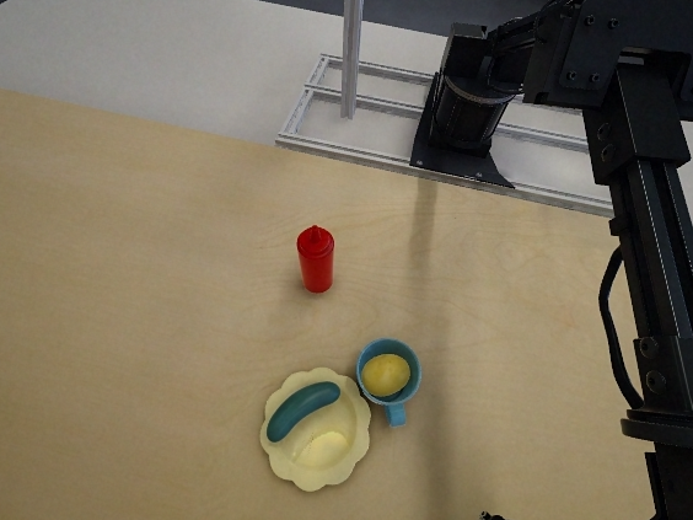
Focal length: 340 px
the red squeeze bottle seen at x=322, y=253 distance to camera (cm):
30.6
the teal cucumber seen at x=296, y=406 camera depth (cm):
29.6
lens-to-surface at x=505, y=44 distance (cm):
33.2
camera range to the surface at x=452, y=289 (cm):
39.0
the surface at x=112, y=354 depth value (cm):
34.1
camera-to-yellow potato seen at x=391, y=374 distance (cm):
30.2
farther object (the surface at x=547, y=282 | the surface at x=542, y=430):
surface at x=547, y=282
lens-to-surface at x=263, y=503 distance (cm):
28.6
